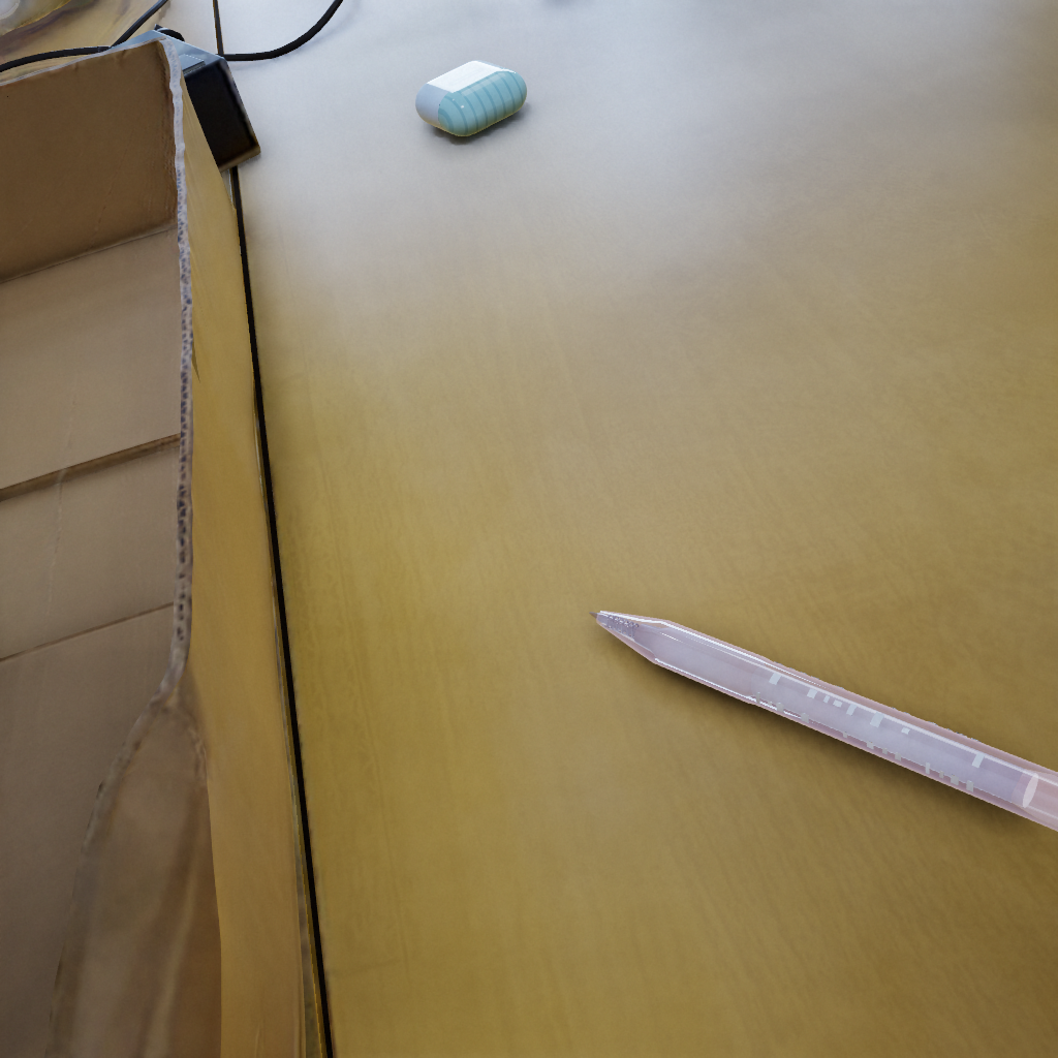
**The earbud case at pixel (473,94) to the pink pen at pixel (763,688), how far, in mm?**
Looks like 362mm.

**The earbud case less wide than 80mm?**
yep

